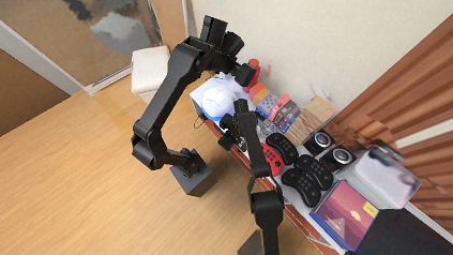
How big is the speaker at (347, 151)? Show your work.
True size ≈ 16.4 cm
Endpoints: (326, 167), (359, 143)
Size in pixels = sqrt((359 - 326)^2 + (167 - 143)^2) = 41 px
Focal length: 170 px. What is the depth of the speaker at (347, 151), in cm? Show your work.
Depth = focal length * true size / size in pixels = 170 * 16.4 / 41 = 68.0 cm
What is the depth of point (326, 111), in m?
0.57
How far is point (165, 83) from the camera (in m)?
0.37
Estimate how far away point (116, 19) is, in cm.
121.0
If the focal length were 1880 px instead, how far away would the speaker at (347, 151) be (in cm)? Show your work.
Depth = focal length * true size / size in pixels = 1880 * 16.4 / 41 = 752.0 cm
